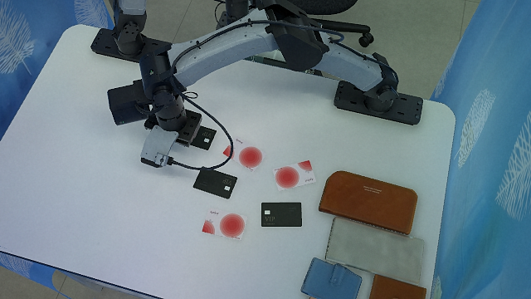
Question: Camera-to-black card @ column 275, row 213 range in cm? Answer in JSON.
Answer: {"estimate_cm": 108.5}

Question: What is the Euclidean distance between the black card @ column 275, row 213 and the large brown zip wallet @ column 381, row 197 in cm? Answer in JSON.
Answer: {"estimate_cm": 22.5}

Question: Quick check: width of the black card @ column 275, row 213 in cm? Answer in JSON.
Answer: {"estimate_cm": 5.4}

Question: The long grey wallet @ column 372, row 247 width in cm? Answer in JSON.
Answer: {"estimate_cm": 9.6}

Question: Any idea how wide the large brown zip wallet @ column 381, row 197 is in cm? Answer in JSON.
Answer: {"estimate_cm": 10.2}

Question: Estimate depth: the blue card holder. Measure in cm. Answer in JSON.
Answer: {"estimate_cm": 100.9}

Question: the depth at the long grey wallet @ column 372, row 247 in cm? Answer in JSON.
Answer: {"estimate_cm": 103.6}

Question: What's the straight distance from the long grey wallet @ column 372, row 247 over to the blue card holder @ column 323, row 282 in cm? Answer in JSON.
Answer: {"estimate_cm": 12.5}

